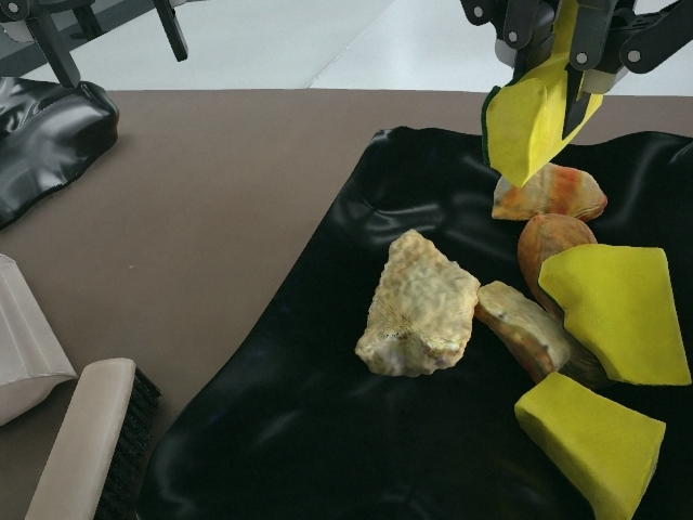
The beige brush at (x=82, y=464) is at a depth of 276 mm.
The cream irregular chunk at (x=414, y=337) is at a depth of 241 mm.
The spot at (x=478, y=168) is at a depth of 375 mm.
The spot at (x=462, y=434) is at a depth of 218 mm.
